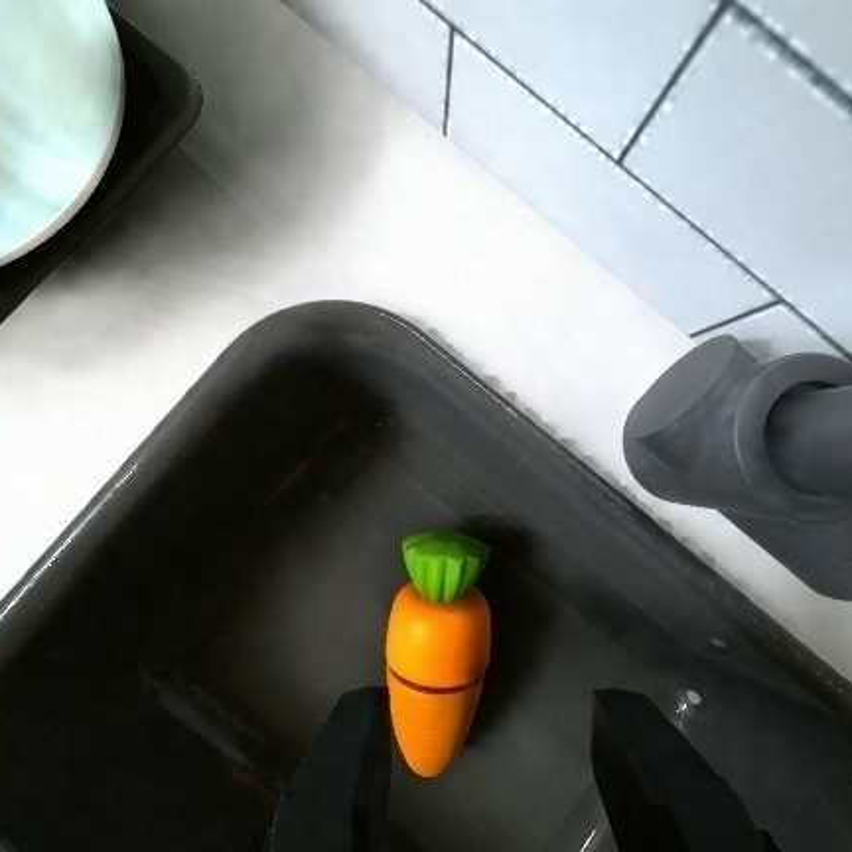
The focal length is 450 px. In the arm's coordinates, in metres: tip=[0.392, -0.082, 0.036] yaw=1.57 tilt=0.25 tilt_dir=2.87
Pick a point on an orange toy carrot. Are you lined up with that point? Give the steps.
Orange toy carrot: pixel (438, 726)
Where the gripper would land: (475, 658)
Gap right in the image ≈ -0.012 m
Gap up in the image ≈ -0.022 m
Image right, in the arm's axes = (cos(yaw), sin(yaw)) = (cos(1.57), sin(1.57)) = (0.001, 1.000)
Image up, in the arm's axes = (-sin(yaw), cos(yaw)) = (-1.000, 0.001)
Move = gap right × image right + gap up × image up = -0.012 × (0.001, 1.000) + (-0.022) × (-1.000, 0.001) = (0.022, -0.012) m
New position = tip + move = (0.392, -0.082) + (0.022, -0.012) = (0.414, -0.094) m
Distance to move = √(0.022² + (-0.012)²) = 0.025 m
Lined up (within 0.02 m)? 0.025 ≥ 0.02, so no
